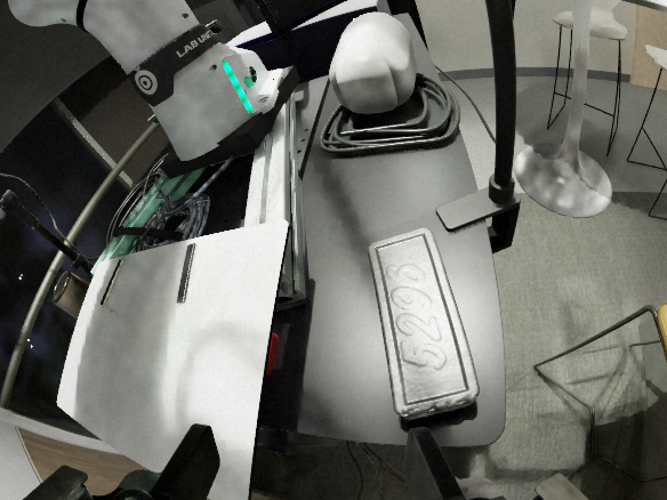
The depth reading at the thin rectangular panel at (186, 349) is nineteen centimetres.
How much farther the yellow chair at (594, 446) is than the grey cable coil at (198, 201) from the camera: twenty-six centimetres.
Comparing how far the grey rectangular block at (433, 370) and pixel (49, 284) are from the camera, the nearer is the grey rectangular block at (433, 370).
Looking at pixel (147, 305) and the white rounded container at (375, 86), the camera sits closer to pixel (147, 305).
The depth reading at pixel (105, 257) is thirty-four centimetres.
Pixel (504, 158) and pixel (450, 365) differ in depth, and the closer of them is pixel (450, 365).
